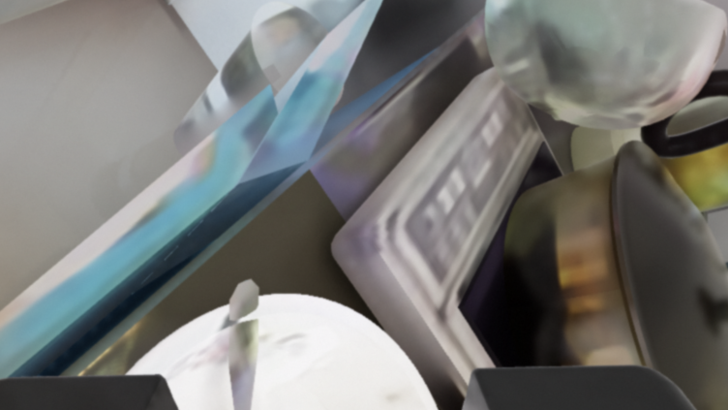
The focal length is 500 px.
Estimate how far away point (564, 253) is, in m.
0.336
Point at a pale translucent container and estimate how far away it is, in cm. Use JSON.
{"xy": [635, 47], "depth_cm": 34.0}
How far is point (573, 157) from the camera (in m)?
0.675
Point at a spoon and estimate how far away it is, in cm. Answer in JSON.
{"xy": [243, 364], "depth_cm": 20.5}
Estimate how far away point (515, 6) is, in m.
0.429
